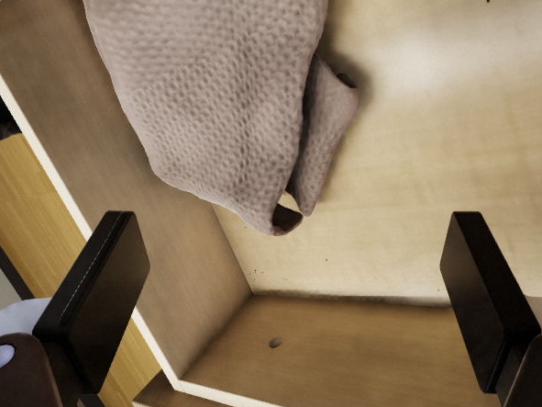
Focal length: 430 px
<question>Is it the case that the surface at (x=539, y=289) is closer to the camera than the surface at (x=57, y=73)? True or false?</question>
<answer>True.</answer>
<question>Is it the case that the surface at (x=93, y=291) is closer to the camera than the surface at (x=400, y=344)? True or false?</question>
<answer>True.</answer>
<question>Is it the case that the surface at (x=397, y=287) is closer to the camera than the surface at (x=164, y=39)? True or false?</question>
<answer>False.</answer>
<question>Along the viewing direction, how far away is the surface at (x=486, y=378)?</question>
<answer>The z-distance from the camera to the surface at (x=486, y=378) is 0.086m.</answer>
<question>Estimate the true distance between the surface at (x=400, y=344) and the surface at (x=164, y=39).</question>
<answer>The estimated distance from the surface at (x=164, y=39) to the surface at (x=400, y=344) is 0.218m.</answer>
